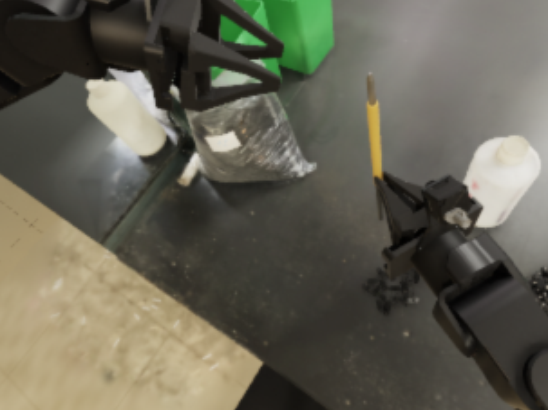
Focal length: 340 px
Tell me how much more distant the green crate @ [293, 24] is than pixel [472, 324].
about 549 millimeters
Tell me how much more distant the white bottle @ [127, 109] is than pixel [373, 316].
about 249 millimeters
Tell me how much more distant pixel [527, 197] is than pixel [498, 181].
about 127 millimeters
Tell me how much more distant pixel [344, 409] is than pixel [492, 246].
about 253 millimeters
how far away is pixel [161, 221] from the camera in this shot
about 823 millimeters
